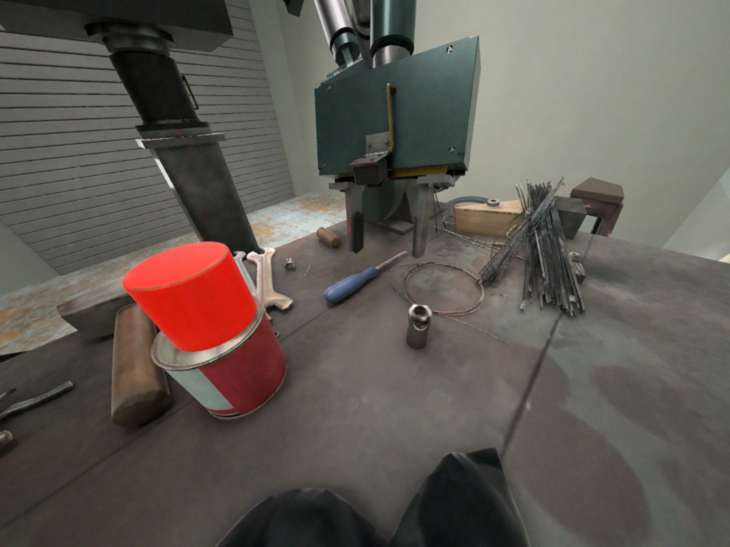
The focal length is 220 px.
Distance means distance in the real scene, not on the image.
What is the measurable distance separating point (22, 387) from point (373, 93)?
1.418ft

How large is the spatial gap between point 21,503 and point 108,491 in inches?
2.15

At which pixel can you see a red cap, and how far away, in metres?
(215, 305), 0.133 metres

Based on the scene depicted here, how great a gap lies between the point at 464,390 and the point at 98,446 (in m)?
0.29

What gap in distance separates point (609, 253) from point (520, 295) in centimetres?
19.8

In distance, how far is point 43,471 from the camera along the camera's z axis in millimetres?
156

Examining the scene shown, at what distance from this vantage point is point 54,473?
0.510ft

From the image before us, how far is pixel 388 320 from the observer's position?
25.2 centimetres

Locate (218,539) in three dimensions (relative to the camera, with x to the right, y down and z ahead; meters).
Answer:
(-0.084, 0.153, 0.126)

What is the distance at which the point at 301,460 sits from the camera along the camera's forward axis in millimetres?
153

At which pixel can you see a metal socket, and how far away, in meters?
(420, 320), 0.194 meters

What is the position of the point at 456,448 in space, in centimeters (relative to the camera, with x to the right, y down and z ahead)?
(6.4, 12.3, 15.4)

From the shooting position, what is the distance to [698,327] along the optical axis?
22.2 centimetres

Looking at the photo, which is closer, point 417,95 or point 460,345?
point 417,95

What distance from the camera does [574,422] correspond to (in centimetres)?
16.2

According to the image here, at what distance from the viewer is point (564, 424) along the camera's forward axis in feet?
0.53

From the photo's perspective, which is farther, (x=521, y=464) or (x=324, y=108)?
(x=324, y=108)

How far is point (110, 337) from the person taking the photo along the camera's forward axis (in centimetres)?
25.6

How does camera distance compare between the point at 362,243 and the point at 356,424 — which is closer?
the point at 356,424
